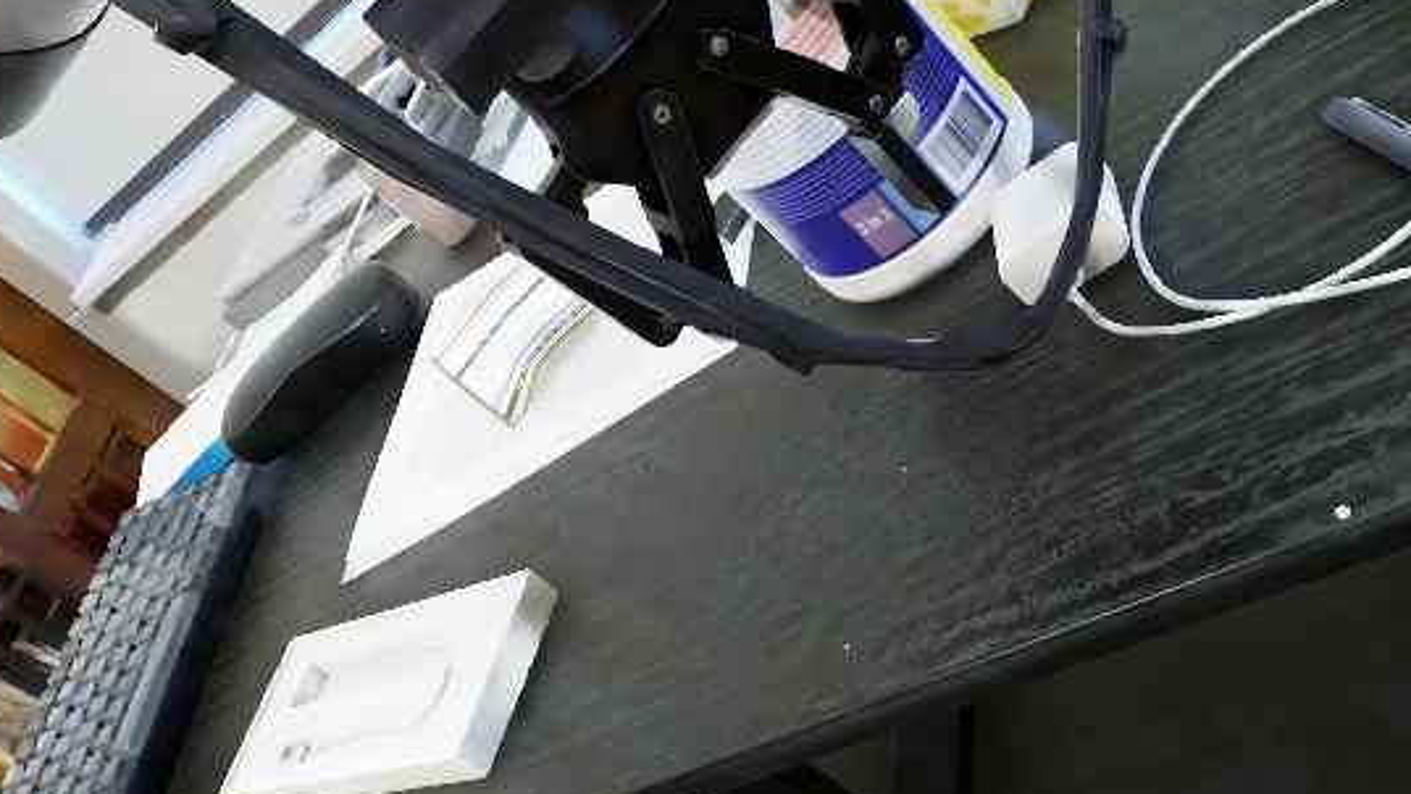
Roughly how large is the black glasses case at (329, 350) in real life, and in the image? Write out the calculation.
Real span ≈ 16.6 cm
Endpoints: (228, 451), (404, 276)
Span in the image = √((404 - 228)² + (451 - 276)²) = 248 px
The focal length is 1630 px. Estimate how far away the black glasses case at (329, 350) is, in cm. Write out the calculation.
Distance = focal length × real span / span in the image = 1630 × 16.6 / 248 = 109.1 cm
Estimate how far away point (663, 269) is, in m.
0.258
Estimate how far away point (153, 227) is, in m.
1.662
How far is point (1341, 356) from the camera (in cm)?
46.4
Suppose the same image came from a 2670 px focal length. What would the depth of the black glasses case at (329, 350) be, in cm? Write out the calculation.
Distance = focal length × real span / span in the image = 2670 × 16.6 / 248 = 178.7 cm
